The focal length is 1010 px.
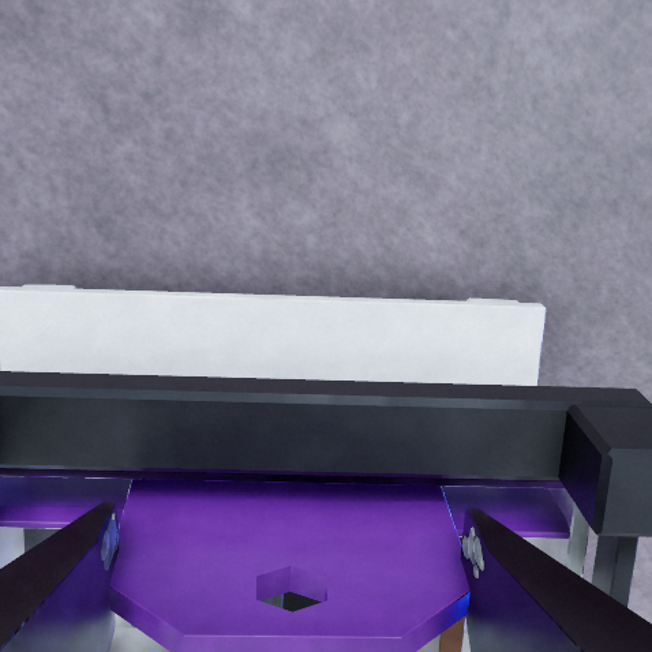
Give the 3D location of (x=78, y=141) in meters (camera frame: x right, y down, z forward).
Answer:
(-0.047, -0.035, 0.191)

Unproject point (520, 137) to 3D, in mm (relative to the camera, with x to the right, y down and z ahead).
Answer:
(37, -36, 196)

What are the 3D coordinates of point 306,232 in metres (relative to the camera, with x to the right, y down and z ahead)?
(-0.004, -0.018, 0.199)

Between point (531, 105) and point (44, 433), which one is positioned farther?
point (531, 105)

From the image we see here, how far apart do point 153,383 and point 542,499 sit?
2.66 inches

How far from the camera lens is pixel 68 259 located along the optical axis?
0.649 feet

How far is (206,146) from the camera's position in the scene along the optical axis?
19.3cm

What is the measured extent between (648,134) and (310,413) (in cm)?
10.1

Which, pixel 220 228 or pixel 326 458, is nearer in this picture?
pixel 326 458

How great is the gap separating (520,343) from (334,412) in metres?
0.059

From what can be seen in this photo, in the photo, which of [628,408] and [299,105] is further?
[299,105]

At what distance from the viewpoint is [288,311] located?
180mm

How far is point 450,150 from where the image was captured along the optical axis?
196 millimetres

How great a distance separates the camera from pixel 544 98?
0.195m

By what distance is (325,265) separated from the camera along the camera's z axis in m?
0.201

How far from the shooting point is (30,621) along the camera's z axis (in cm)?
9.8

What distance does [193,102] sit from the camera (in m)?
0.191

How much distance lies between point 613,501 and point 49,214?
4.77 inches

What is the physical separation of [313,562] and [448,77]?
10.1 centimetres

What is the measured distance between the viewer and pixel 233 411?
13.6 cm
